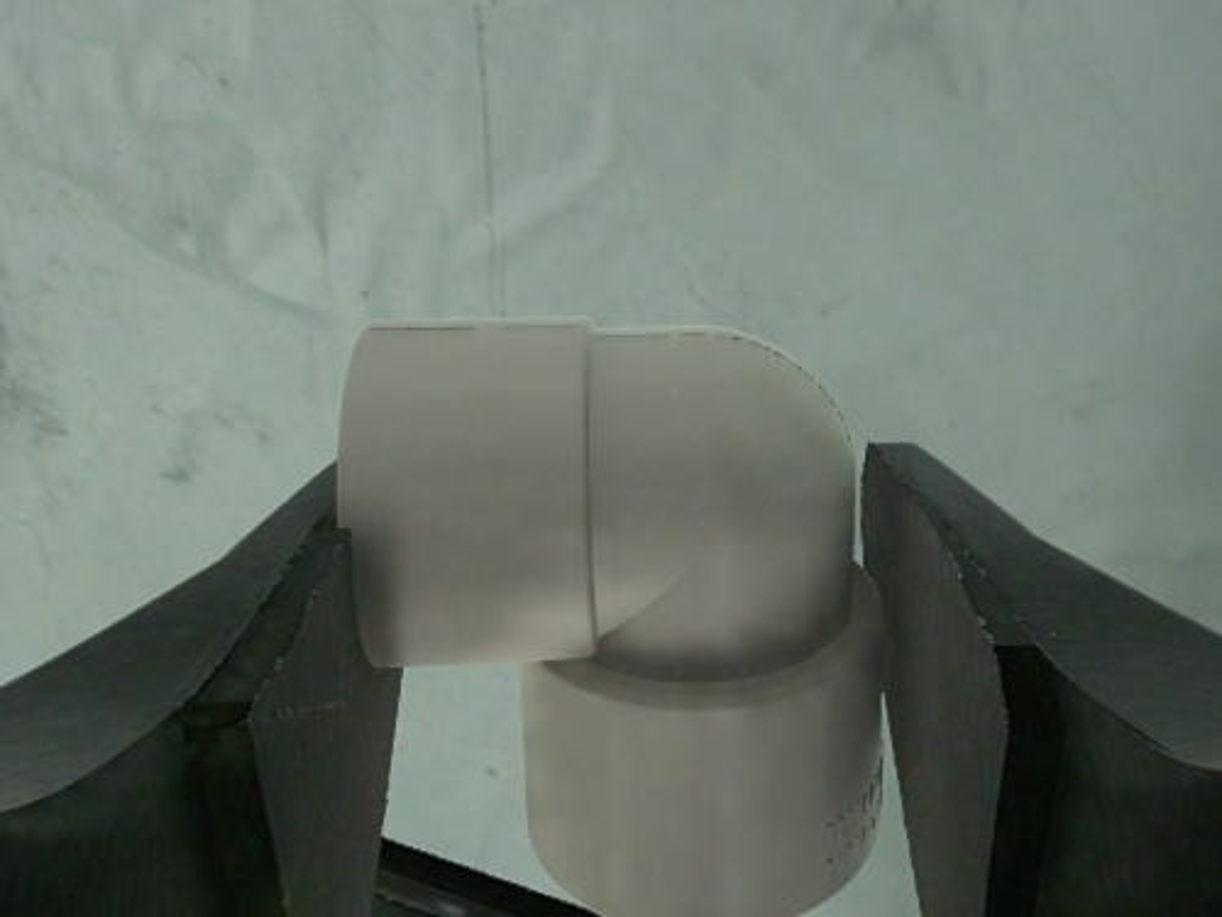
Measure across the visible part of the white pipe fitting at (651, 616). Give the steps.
Actual span ≈ 4.9 cm
Edge pixels: (359, 621), (881, 613)
Apparent span = √((881 - 359)² + (621 - 613)²) = 522 px
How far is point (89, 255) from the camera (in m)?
0.297
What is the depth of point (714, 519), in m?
0.122
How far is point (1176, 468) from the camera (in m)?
0.239
